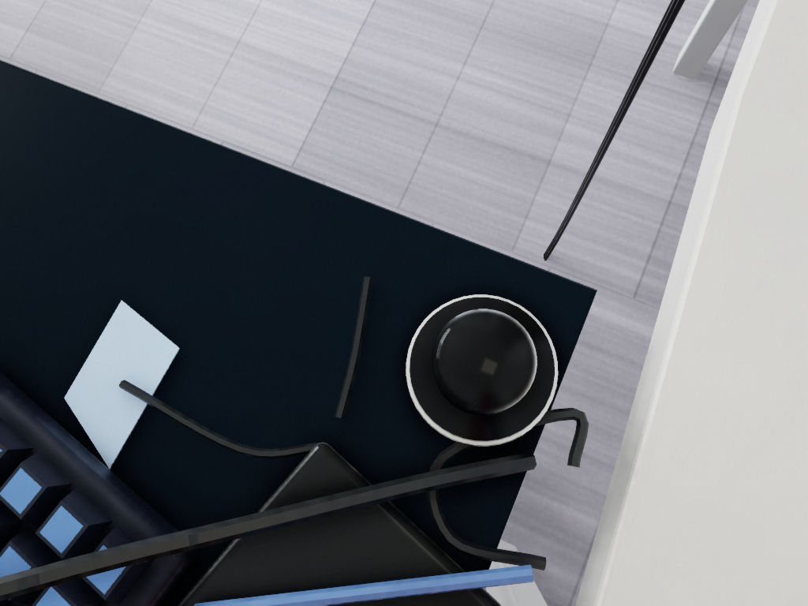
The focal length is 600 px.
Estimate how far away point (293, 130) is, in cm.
104.5
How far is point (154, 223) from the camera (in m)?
0.234
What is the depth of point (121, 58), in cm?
110.8
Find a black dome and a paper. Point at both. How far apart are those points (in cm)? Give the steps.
Black dome: at (473, 343), depth ≈ 18.1 cm
Paper: at (98, 385), depth ≈ 21.9 cm
Offset in the image plane ≈ 13.3 cm
Depth offset = 21.9 - 18.1 = 3.8 cm
Total distance = sqrt(offset in the image plane^2 + depth offset^2) = sqrt(13.3^2 + 3.8^2) = 13.8 cm
